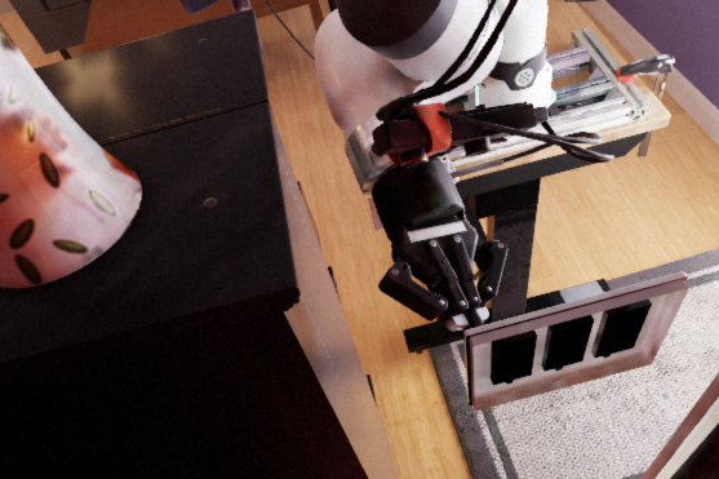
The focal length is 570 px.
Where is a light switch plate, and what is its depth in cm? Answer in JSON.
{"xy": [603, 337], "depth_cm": 46.8}
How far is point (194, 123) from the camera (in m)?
0.51
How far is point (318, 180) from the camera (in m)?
2.38
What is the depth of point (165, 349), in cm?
43.3
